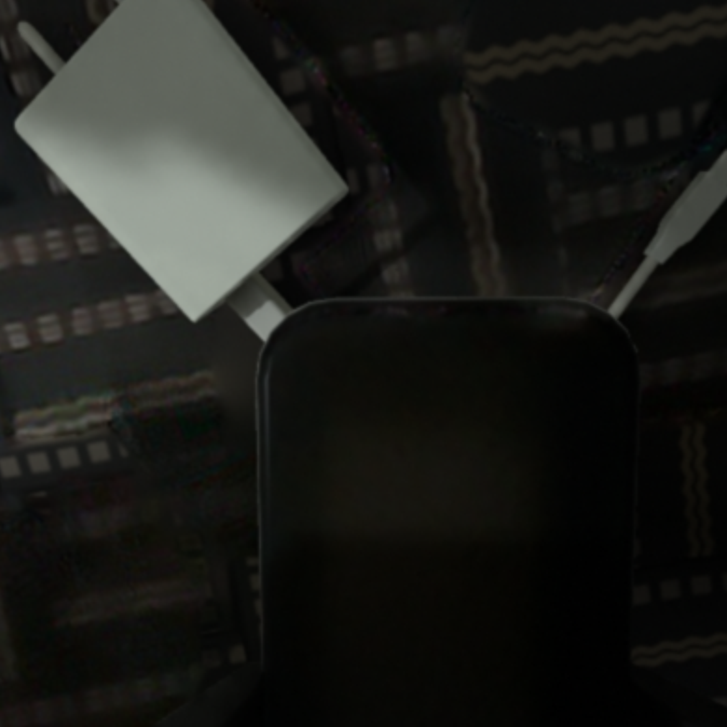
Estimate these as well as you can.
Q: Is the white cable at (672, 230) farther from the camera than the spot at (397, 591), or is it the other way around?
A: The white cable at (672, 230)
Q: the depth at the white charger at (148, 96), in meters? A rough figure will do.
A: 0.12 m
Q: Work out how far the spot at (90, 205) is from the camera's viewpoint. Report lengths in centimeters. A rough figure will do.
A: 13 cm
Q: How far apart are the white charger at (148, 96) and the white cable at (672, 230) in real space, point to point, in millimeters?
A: 119 mm
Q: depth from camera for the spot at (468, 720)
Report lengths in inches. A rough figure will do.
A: 3 in
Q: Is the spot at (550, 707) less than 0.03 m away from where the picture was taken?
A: Nope
